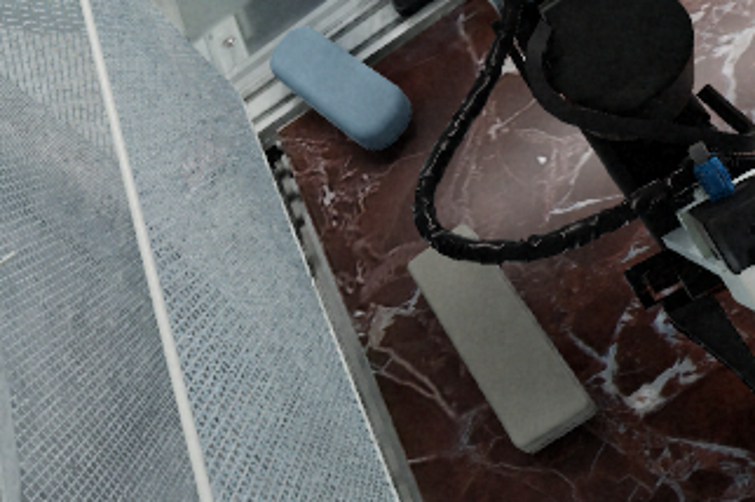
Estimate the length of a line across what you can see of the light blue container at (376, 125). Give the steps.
Actual size ≈ 5.7 cm
Opposite edges: (321, 112), (360, 61)
Size in the image = √((360 − 321)² + (112 − 61)²) = 64 px
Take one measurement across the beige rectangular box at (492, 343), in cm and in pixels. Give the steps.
Actual size ≈ 5.8 cm
Opposite edges: (464, 361), (534, 317)
Size in the image = √((534 − 464)² + (361 − 317)²) = 83 px
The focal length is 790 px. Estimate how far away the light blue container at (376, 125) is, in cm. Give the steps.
Distance from the camera = focal length × actual size ÷ size in the image = 790 × 5.7 ÷ 64 = 70.4 cm
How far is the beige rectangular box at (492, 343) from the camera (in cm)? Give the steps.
Distance from the camera = focal length × actual size ÷ size in the image = 790 × 5.8 ÷ 83 = 55.2 cm
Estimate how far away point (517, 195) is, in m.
0.622
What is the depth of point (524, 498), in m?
0.546
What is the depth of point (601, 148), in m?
0.438
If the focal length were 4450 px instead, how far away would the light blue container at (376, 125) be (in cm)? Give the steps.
Distance from the camera = focal length × actual size ÷ size in the image = 4450 × 5.7 ÷ 64 = 396.3 cm
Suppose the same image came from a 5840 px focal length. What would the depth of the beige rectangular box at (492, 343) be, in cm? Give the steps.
Distance from the camera = focal length × actual size ÷ size in the image = 5840 × 5.8 ÷ 83 = 408.1 cm
